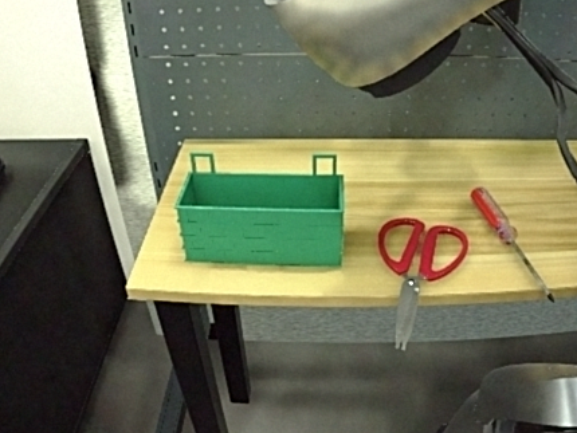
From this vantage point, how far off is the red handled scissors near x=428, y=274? 19.5in
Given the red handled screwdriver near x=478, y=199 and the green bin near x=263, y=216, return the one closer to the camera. the green bin
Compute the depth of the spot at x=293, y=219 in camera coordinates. 19.2in
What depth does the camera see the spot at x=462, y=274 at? 19.8in
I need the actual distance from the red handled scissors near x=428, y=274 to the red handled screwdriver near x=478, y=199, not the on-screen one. 5.2in
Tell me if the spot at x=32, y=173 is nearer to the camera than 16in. no
